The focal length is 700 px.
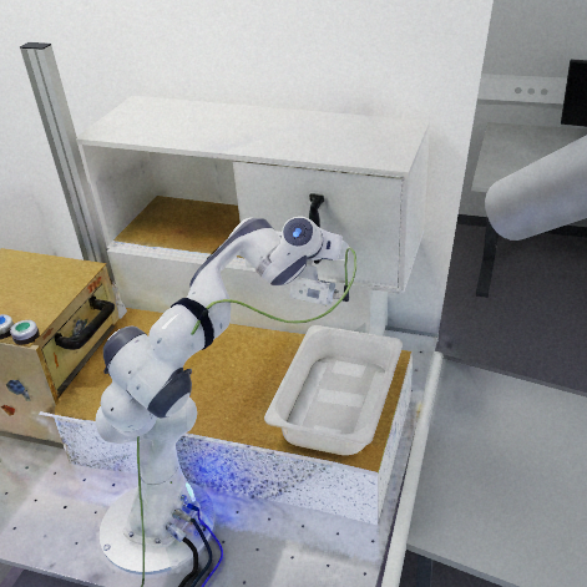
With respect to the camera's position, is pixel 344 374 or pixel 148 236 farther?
pixel 148 236

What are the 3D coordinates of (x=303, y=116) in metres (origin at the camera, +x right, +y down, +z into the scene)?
(0.031, -0.547, 2.154)

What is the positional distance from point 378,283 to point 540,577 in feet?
2.90

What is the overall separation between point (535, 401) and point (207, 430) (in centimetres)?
104.0

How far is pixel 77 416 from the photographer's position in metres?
2.08

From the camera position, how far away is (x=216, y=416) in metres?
2.03

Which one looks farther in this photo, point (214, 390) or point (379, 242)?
point (214, 390)

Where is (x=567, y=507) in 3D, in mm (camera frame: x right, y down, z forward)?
(752, 587, 1918)

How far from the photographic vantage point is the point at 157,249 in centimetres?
230.1

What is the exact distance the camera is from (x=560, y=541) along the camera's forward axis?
1.84 m

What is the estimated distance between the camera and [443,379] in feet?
7.69

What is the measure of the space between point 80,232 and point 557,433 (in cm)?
161.8

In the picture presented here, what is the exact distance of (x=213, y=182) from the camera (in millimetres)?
2476

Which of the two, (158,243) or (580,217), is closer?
(580,217)

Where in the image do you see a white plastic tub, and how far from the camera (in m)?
[322, 406], 2.021 m

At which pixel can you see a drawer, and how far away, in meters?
(70, 348), 2.096 meters

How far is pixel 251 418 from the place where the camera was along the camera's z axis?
6.610 ft

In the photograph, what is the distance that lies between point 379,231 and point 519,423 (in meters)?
0.77

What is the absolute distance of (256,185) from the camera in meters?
2.00
